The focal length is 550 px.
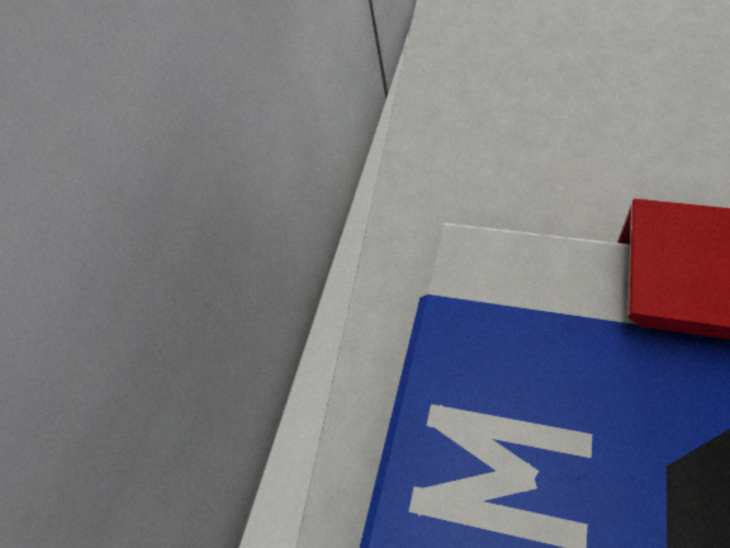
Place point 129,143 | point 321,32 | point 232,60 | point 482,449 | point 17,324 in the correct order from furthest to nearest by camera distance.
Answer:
1. point 321,32
2. point 232,60
3. point 129,143
4. point 17,324
5. point 482,449

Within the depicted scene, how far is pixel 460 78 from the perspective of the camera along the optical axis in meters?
0.166

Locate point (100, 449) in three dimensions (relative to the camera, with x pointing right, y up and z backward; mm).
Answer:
(-74, -49, -162)

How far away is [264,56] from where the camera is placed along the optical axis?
8.68 inches

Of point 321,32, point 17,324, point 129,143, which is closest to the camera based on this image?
point 17,324

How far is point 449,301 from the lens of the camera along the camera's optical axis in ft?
0.240

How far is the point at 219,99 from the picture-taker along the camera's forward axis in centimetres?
19.6

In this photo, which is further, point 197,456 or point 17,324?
point 197,456

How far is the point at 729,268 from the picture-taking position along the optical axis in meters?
0.064

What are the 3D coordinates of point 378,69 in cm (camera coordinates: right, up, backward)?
(0.9, 13.4, -36.4)

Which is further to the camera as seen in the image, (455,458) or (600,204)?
(600,204)

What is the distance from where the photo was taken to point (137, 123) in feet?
0.522

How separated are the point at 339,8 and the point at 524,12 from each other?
0.136m

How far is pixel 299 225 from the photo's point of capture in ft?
0.905

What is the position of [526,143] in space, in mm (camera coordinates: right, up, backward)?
(44, 35, -148)

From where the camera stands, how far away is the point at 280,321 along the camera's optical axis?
269mm

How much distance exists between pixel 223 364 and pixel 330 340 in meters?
0.079

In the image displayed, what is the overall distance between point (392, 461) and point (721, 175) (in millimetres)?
119

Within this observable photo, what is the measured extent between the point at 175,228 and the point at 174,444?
7.5 centimetres

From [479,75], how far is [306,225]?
0.456 ft

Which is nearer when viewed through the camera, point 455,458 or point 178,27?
point 455,458

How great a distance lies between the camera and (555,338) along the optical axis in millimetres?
68
